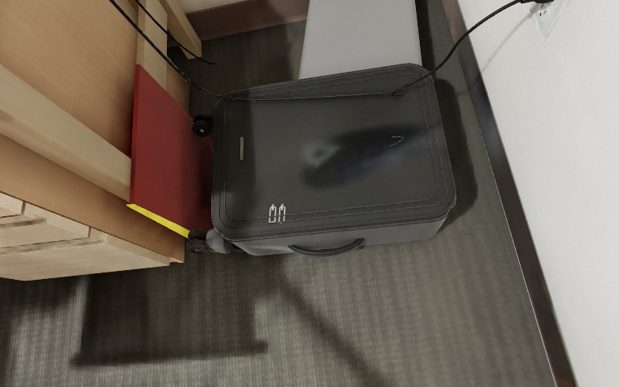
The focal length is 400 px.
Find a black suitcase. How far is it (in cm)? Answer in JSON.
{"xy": [400, 169], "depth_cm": 81.4}
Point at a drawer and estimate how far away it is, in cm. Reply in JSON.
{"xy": [90, 256], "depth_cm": 82.2}
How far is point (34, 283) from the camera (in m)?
1.096
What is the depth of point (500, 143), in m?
0.921
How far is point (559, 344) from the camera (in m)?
0.783
